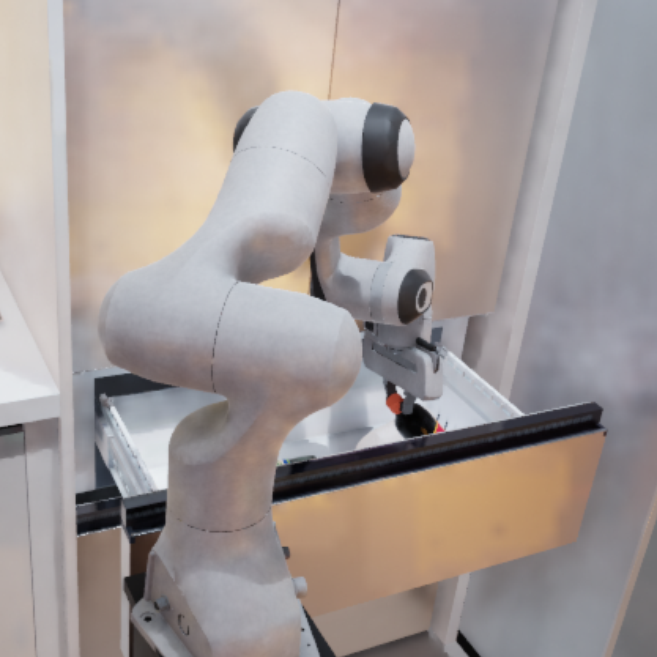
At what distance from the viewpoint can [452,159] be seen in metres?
1.61

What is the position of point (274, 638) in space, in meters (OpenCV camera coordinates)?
(-0.054, 0.312, 0.960)

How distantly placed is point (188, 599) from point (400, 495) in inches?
20.64

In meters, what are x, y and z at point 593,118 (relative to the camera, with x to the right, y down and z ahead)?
(0.441, -0.349, 1.587)

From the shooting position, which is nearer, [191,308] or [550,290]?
[191,308]

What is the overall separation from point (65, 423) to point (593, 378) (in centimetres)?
89.2

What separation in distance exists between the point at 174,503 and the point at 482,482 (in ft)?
2.18

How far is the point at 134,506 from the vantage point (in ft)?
4.06

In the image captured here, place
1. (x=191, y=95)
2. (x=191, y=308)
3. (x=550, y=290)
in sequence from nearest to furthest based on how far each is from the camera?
1. (x=191, y=308)
2. (x=191, y=95)
3. (x=550, y=290)

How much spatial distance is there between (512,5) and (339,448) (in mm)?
836

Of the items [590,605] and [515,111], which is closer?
[515,111]

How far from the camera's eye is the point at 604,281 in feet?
5.29

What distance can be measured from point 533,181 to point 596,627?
32.37 inches

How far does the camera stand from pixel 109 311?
88.8 centimetres

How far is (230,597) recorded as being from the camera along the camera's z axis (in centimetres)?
95.6

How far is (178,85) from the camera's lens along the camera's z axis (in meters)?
1.34

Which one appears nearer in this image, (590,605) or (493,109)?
(493,109)

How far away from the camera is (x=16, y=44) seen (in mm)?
1352

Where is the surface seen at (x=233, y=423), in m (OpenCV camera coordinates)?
(-0.089, 0.089, 0.903)

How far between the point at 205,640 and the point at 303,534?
1.417ft

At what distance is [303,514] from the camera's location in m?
1.35

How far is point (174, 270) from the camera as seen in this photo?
35.32 inches

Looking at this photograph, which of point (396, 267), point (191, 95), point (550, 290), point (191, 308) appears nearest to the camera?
point (191, 308)
